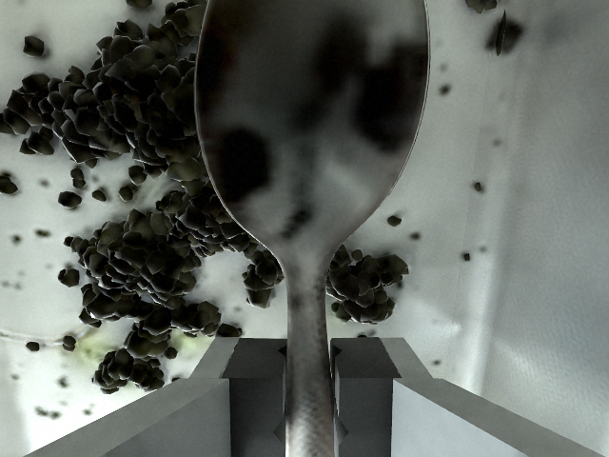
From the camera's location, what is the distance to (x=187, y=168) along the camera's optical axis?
0.088 metres

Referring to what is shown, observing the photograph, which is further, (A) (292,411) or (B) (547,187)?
(B) (547,187)

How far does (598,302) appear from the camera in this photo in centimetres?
6.8

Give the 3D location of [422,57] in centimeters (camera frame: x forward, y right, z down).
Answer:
(4.6, 1.8, -2.5)

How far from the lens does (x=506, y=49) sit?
0.086m

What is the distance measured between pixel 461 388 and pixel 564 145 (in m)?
0.066

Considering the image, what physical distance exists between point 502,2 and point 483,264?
0.074m

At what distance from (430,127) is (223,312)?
0.289ft

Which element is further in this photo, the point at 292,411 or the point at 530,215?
the point at 530,215

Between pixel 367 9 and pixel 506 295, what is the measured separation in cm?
8.9

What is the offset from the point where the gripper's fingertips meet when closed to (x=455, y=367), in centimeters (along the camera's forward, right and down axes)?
(4.5, 5.3, 2.0)

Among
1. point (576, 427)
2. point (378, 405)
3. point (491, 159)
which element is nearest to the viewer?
point (378, 405)

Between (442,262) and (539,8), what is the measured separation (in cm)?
7.3

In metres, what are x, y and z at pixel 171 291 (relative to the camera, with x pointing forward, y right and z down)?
(0.097, -0.041, 0.020)

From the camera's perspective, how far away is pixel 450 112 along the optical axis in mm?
91

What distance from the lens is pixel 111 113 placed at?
81 mm

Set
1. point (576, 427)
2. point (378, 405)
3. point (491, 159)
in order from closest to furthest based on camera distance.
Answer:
point (378, 405) < point (576, 427) < point (491, 159)

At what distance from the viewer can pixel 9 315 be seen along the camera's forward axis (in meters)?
0.104

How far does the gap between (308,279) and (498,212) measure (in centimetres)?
7.3

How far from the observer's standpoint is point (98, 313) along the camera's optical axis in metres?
0.095

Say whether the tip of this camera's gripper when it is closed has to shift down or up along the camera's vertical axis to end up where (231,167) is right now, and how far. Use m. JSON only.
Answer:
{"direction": "up", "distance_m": 0.039}

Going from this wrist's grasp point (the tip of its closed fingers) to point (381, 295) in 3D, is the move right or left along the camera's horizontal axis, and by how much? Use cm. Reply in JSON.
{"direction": "right", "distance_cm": 2.4}

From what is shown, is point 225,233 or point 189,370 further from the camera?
point 189,370

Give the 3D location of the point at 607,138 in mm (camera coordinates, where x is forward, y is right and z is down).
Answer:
(65, 63, -19)

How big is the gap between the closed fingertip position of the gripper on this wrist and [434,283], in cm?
5.8

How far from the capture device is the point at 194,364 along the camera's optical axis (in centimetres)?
11.0

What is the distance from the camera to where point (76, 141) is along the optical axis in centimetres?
8.4
